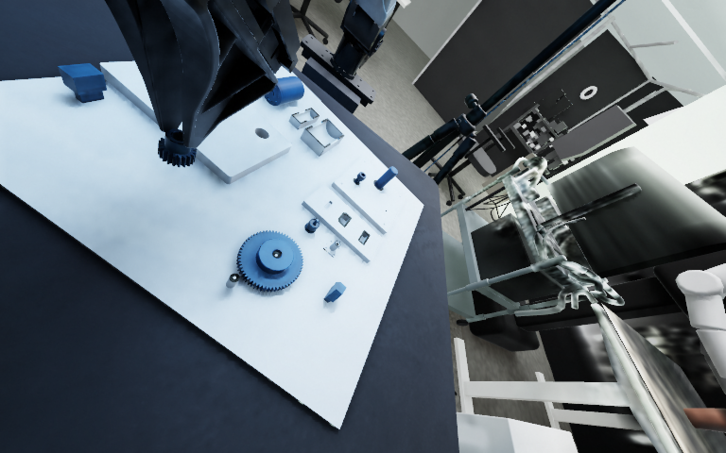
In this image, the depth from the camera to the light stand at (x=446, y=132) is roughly 52.4 cm.
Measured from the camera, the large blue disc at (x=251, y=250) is 21.2 cm away.
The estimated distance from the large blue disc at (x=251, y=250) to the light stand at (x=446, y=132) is 49.6 cm.
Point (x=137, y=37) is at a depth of 10.8 cm.
